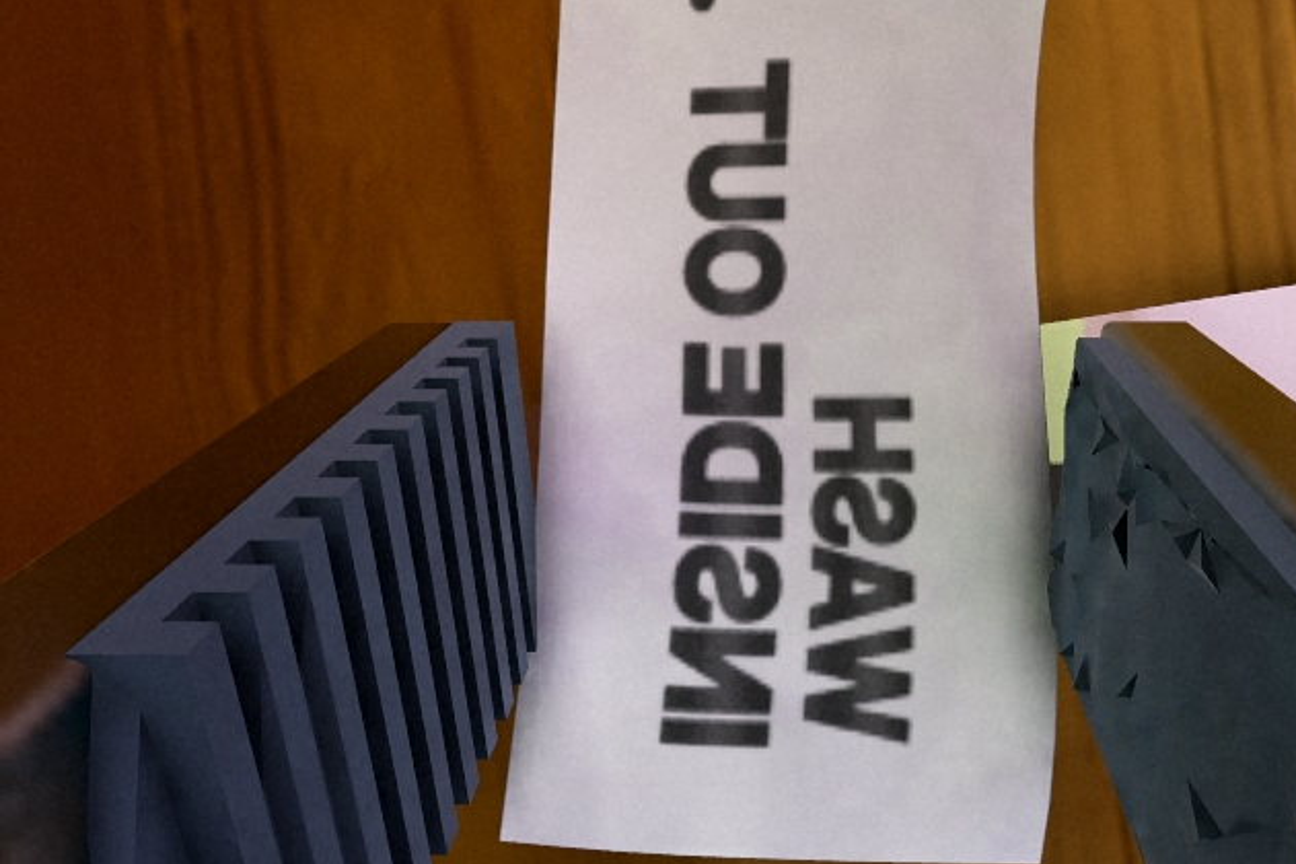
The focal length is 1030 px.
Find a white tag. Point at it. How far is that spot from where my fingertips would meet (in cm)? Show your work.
Where the fingertips would meet: at (785, 482), depth ≈ 7.4 cm
White tag: at (821, 221), depth ≈ 7.7 cm
Ahead = object depth − fingertip depth = 7.7 − 7.4 = 0.3 cm
Right of the fingertips ≈ 0.3 cm
Down from the fingertips ≈ -2.0 cm
Straight-line distance = √(ahead² + right² + down²) = √(0.3² + 0.3² + (-2.0)²) = 2.0 cm
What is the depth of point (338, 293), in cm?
13.6
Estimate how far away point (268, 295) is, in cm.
13.7
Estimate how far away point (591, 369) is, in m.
0.077
